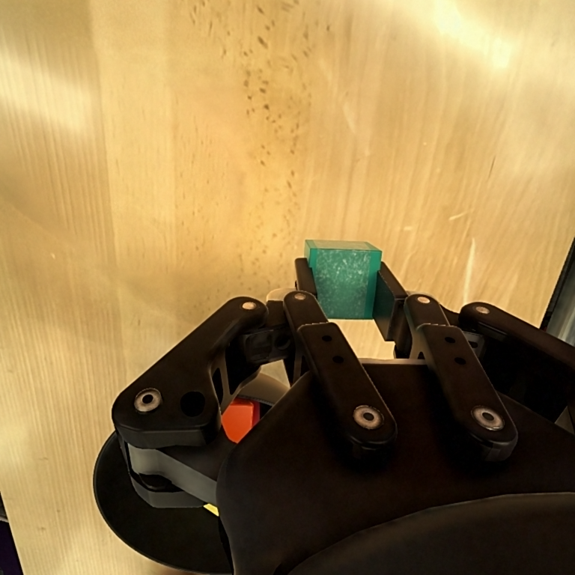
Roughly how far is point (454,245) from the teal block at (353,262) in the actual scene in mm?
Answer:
About 133 mm.
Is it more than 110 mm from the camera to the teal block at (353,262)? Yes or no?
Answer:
Yes.
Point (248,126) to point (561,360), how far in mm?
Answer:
About 197 mm.
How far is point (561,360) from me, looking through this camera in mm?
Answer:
About 94 mm.
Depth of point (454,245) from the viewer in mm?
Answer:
About 243 mm.
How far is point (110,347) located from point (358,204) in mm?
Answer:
About 216 mm.
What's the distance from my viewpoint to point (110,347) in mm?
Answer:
About 262 mm.
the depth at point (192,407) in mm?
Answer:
About 70 mm.
